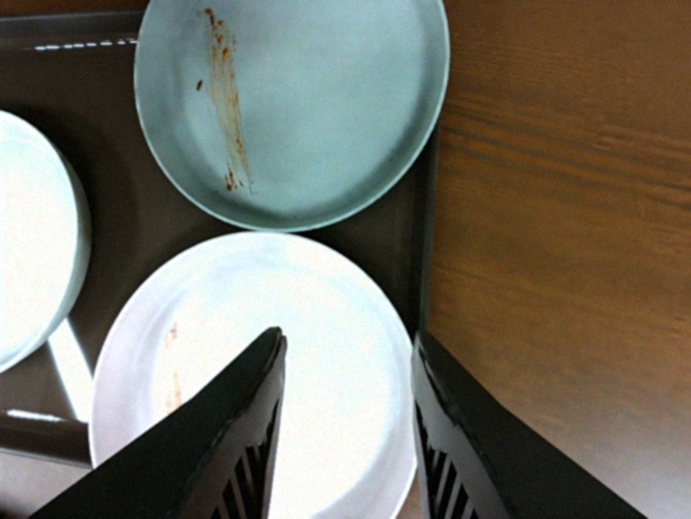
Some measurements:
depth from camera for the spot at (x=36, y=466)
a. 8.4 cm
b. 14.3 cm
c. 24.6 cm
c. 24.6 cm
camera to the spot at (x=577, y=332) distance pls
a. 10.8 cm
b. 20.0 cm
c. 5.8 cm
b. 20.0 cm
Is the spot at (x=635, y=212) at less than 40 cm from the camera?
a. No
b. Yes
b. Yes
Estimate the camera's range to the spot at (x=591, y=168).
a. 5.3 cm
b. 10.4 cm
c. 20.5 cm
c. 20.5 cm
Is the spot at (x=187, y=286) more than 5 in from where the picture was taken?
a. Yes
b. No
a. Yes
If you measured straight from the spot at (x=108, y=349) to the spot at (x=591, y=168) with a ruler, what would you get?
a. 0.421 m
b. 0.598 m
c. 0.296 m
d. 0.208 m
c. 0.296 m
